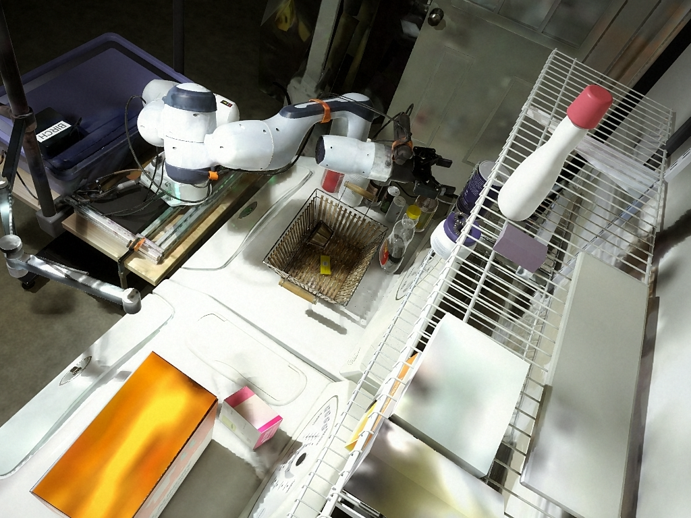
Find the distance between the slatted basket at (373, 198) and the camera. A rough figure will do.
roughly 1.6 m
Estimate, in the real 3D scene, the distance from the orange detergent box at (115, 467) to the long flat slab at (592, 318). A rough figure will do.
roughly 0.8 m
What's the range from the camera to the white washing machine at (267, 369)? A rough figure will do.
roughly 1.3 m
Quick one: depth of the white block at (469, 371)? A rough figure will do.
roughly 0.6 m
